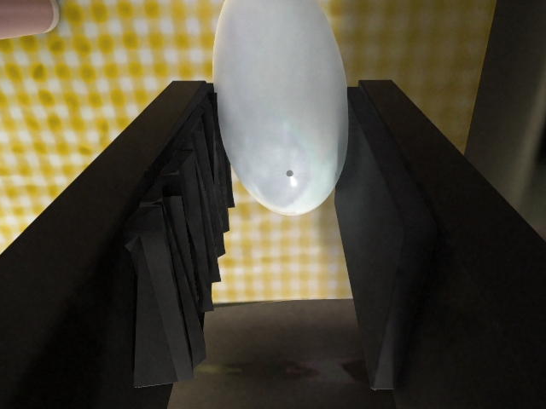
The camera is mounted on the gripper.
Which one is deeper in the image, point (448, 3) or point (256, 340)?
A. point (448, 3) B. point (256, 340)
=> B.
whether the white bottle @ (281, 47) is farther from the viewer than point (490, 164)
A. No B. Yes
=> A.
Need depth of point (296, 280) from the camera.
A. 38.1 centimeters B. 123.7 centimeters C. 68.6 centimeters
=> A.
How far is point (188, 388) from me, looking through this camera?
A. 111.2 centimeters B. 434.6 centimeters C. 219.9 centimeters
=> A.
Guess how far point (101, 132) is from the lens.
A. 88.9 centimeters B. 63.0 centimeters C. 31.6 centimeters D. 44.6 centimeters
=> C.
The white bottle @ (281, 47) from point (448, 3), distance?
A. 46.9 centimeters B. 26.7 centimeters C. 82.3 centimeters D. 15.2 centimeters
=> B.
How far apart are point (188, 388) and point (101, 132) in real space, point to point?
A. 100.0 centimeters B. 163.2 centimeters C. 434.7 centimeters D. 266.3 centimeters
=> A.
Estimate the real-world distance between point (508, 164) and point (296, 280).
A. 66.6 centimeters B. 41.8 centimeters
=> B.
